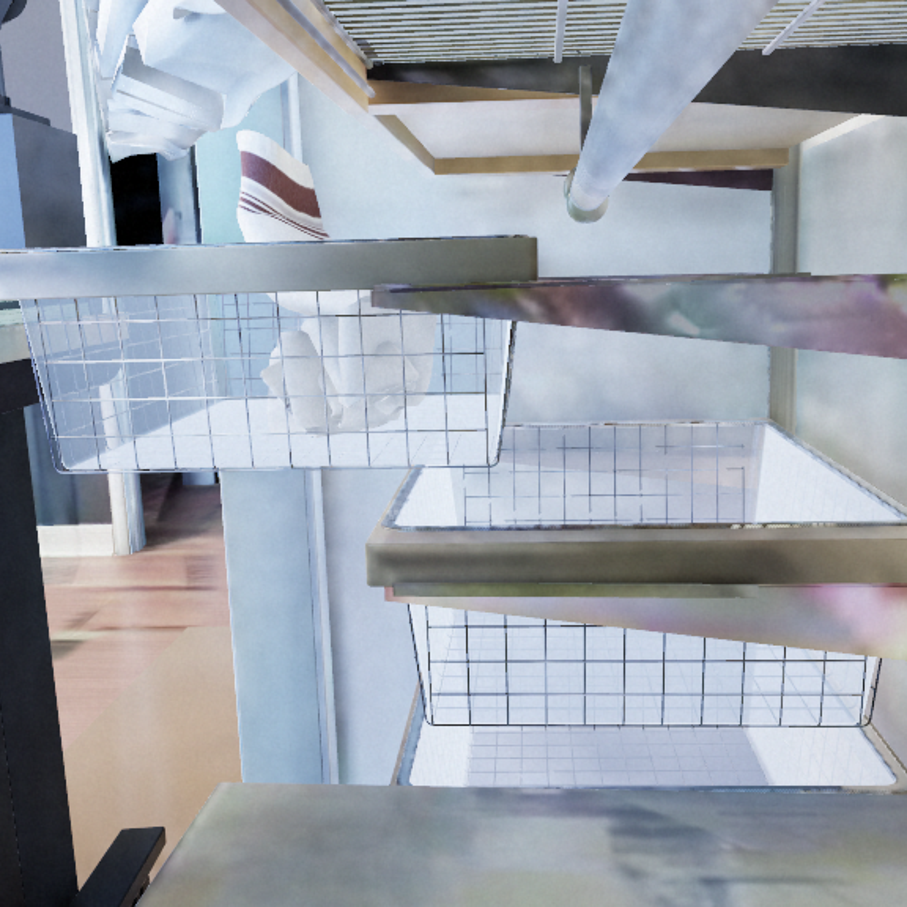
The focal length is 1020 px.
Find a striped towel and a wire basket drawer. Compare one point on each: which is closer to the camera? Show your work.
Striped towel: at (287, 185), depth: about 98.6 cm
Wire basket drawer: at (118, 362), depth: about 81.9 cm
Comparison: 81.9 < 98.6
Answer: wire basket drawer
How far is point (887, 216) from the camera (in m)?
0.970
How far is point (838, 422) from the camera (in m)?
1.140
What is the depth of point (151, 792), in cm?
178.6
